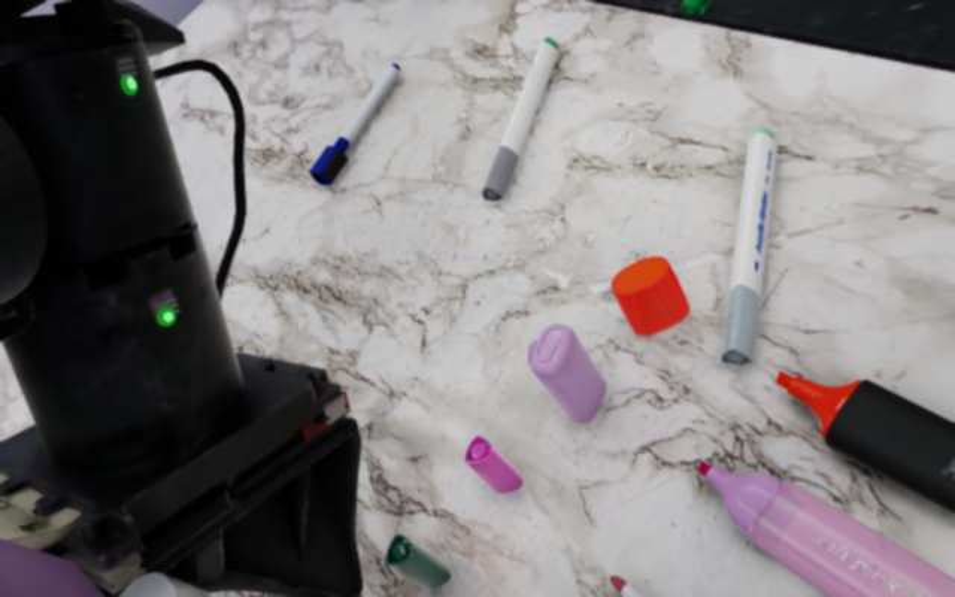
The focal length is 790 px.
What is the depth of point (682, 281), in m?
0.354
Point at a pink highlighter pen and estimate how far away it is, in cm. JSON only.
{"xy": [881, 570], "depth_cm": 24.1}
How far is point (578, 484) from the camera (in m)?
0.320
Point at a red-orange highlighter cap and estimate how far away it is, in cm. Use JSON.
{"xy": [655, 305], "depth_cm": 33.0}
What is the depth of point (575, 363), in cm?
31.3
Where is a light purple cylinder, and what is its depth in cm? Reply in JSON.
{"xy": [572, 385], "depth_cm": 31.4}
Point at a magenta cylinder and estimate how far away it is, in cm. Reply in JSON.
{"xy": [482, 454], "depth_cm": 31.2}
